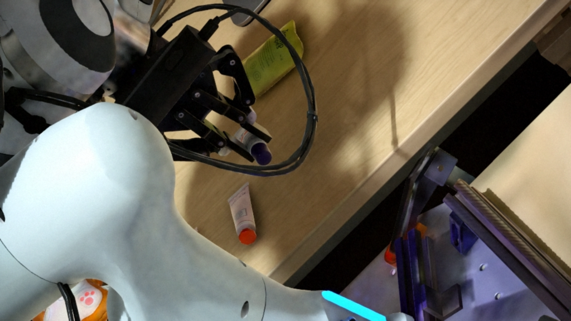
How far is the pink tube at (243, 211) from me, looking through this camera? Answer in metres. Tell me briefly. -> The camera is 2.31m from the pink tube at (243, 211).
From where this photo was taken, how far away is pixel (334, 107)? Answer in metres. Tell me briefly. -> I'd say 2.30m.
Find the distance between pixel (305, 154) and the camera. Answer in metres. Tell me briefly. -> Maybe 2.07m.
